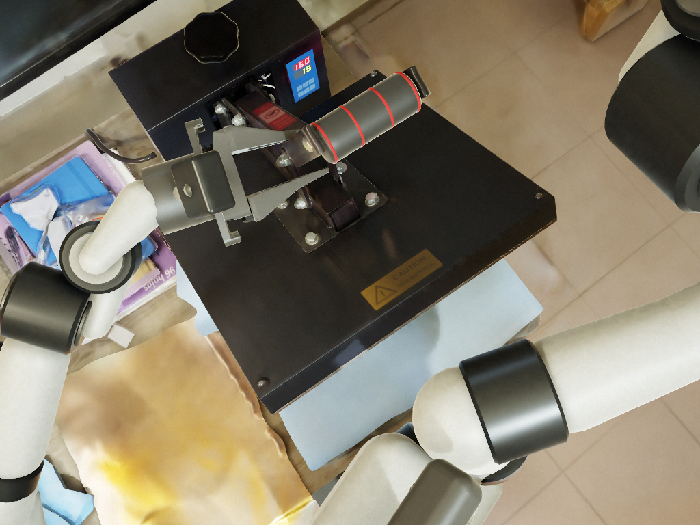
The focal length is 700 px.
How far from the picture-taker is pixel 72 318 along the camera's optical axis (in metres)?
0.548

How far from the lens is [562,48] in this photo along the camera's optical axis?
2.046m

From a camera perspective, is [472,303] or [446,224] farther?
[472,303]

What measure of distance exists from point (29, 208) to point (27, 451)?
550 millimetres

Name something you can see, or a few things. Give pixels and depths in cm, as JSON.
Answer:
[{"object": "small white label", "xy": [124, 339], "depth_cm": 105.6}]

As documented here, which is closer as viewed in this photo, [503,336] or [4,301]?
[4,301]

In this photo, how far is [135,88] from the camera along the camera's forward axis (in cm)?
89.3

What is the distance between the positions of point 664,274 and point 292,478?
1294 millimetres

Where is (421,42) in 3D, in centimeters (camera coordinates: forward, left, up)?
(203.4, -20.6, 63.4)

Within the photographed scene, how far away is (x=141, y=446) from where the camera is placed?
1.012m

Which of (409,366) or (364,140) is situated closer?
(364,140)

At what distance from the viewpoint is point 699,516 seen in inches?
67.66

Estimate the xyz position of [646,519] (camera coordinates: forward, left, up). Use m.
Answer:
(1.712, -0.720, -0.624)

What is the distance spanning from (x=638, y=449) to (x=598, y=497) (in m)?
0.159

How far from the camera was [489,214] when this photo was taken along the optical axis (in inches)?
29.38

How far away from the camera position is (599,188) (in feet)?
6.350

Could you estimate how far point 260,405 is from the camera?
3.413ft

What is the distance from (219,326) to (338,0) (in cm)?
150.8
